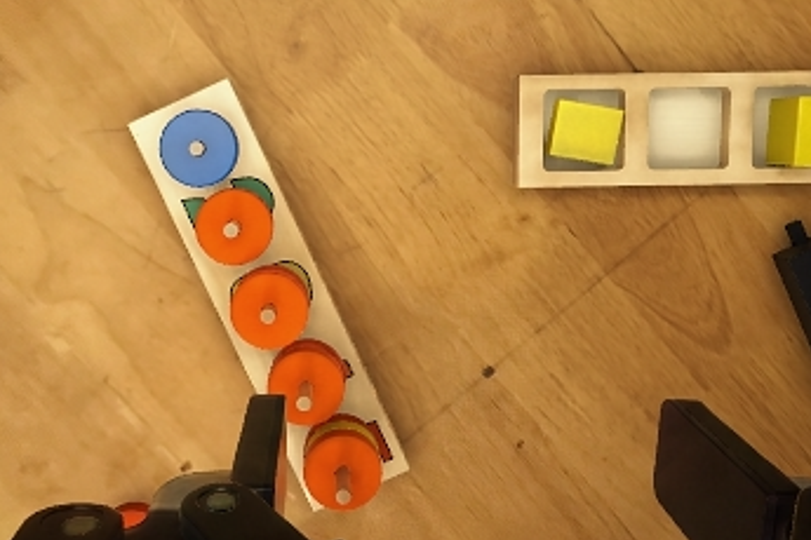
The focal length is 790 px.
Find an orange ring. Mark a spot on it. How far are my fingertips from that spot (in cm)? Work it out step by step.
Where the fingertips would meet: pixel (460, 421), depth ≈ 16.7 cm
Orange ring: pixel (212, 212), depth ≈ 36.9 cm
Forward = object depth - fingertip depth = 36.9 - 16.7 = 20.2 cm
Right of the fingertips ≈ -8.5 cm
Down from the fingertips ≈ -4.6 cm
Distance = √(forward² + right² + down²) = √(20.2² + (-8.5)² + (-4.6)²) = 22.4 cm
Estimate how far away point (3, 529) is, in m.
0.41
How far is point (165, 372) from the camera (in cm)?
40.0
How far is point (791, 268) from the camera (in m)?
0.38
